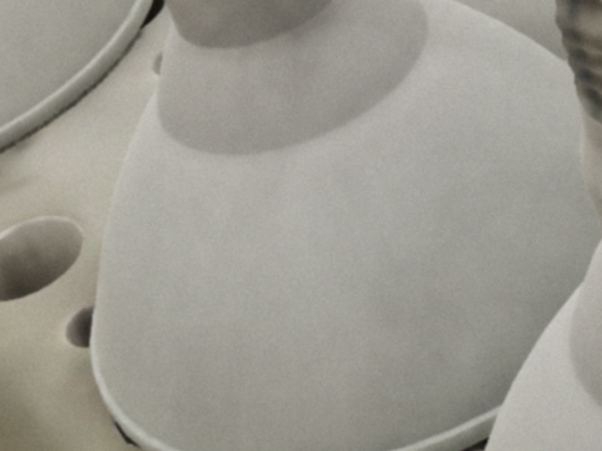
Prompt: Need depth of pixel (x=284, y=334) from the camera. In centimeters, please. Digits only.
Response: 40.2

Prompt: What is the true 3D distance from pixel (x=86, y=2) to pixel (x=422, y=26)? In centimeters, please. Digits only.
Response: 15.2

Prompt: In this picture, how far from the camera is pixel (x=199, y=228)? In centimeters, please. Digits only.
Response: 40.8

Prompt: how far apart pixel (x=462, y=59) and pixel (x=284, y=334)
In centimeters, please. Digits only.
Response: 6.0

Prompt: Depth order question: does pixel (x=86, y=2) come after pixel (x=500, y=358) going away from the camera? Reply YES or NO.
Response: YES

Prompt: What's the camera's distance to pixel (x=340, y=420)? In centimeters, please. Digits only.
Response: 40.2

